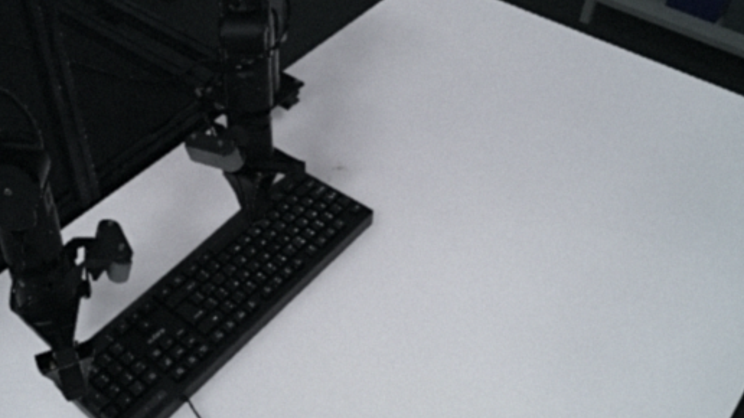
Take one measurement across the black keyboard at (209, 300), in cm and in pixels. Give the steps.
Physical span ≈ 43.5 cm
Edge pixels: (88, 417), (330, 186)
Span in the image = √((330 - 88)² + (417 - 186)²) = 335 px
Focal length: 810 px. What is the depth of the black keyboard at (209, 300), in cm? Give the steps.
Distance from the camera = focal length × physical span / span in the image = 810 × 43.5 / 335 = 105.2 cm
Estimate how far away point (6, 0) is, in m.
1.546
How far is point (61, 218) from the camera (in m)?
1.137
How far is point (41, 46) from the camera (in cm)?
95.8
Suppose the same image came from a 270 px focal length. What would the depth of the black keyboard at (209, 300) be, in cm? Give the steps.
Distance from the camera = focal length × physical span / span in the image = 270 × 43.5 / 335 = 35.1 cm
